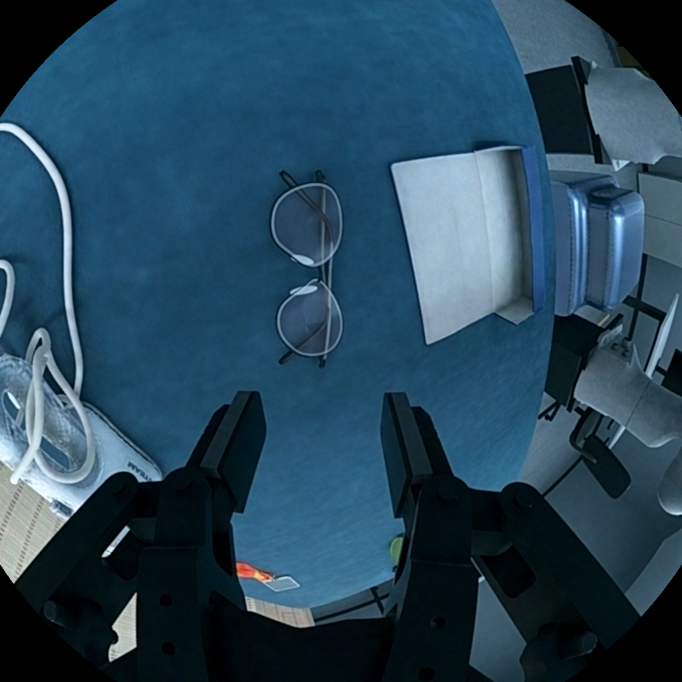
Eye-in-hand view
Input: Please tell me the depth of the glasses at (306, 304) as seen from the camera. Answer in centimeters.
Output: About 18.2 cm.
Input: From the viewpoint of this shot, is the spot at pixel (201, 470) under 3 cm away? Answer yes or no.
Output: no
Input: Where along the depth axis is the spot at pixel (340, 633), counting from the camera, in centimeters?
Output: I'd say 2.8 cm.
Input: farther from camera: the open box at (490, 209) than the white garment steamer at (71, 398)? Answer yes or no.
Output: yes
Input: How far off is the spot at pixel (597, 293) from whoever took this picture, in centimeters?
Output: Approximately 35.2 cm.
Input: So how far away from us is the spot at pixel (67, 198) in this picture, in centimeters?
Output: I'd say 10.3 cm.
